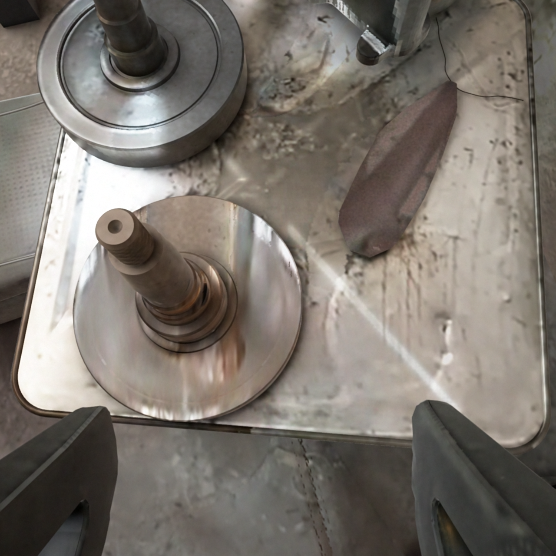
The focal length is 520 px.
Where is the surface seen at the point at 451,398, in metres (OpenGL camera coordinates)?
(0.076, -0.053, -0.231)

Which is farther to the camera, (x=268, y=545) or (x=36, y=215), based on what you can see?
(x=268, y=545)

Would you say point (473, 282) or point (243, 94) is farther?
point (243, 94)

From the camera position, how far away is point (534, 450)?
46.8 cm

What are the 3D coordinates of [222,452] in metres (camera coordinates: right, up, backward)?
(-0.051, -0.159, -0.475)

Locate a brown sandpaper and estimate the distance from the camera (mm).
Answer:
(428, 127), 257 mm

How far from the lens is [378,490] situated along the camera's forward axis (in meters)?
0.463

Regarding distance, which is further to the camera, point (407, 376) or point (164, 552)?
point (164, 552)

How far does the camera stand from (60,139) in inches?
10.52

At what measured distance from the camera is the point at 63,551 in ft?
0.241

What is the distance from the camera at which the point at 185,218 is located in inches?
9.56

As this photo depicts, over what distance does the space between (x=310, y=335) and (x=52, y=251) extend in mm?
131

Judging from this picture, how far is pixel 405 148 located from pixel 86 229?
16.2cm

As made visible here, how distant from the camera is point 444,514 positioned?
0.249ft

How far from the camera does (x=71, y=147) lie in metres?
0.267

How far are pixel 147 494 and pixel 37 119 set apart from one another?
0.342 m

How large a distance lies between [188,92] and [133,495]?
368mm

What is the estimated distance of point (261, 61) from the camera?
277 millimetres
